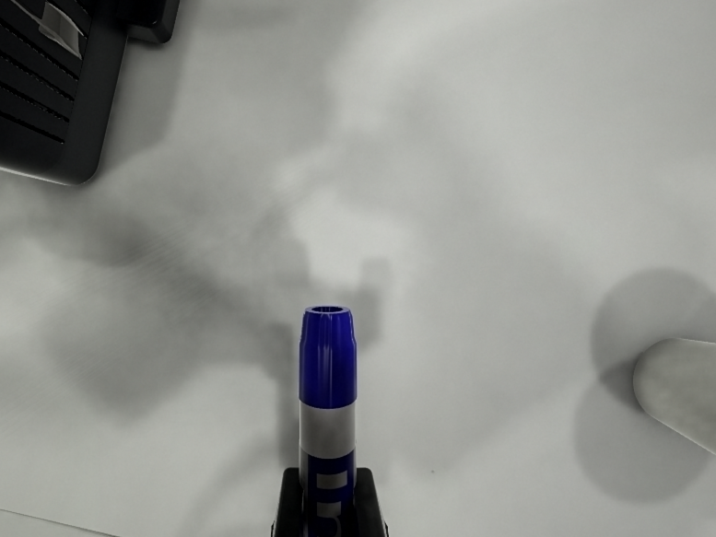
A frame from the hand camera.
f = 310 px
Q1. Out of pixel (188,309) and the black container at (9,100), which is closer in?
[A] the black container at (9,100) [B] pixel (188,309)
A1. [A] the black container at (9,100)

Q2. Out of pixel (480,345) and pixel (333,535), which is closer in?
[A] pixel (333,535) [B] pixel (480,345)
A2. [A] pixel (333,535)

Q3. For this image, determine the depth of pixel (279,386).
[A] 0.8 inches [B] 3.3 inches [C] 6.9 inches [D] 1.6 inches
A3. [C] 6.9 inches

